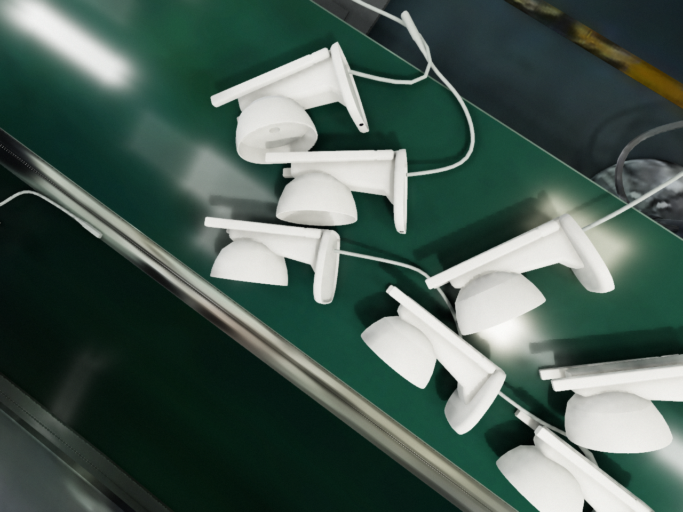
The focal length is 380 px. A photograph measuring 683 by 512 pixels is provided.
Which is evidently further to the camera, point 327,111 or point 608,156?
point 608,156

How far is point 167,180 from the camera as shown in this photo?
0.501 metres

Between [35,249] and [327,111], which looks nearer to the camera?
[327,111]

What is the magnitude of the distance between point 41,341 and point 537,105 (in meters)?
1.321

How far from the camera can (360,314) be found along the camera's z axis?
0.472 meters

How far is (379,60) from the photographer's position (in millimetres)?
422

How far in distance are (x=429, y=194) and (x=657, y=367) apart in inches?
10.99

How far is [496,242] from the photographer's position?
1.396 feet

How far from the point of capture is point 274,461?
538 mm

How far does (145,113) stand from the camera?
0.493 m

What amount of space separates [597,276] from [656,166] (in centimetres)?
102.9

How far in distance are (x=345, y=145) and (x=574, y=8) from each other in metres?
1.074

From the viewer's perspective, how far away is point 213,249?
1.647 ft

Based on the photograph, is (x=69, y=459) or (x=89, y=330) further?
(x=69, y=459)

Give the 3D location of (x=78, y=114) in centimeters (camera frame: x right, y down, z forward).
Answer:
(-35.9, -19.3, 51.4)

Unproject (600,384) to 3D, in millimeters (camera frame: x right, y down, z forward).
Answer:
(254, 127, 370)

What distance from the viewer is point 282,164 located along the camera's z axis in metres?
0.464
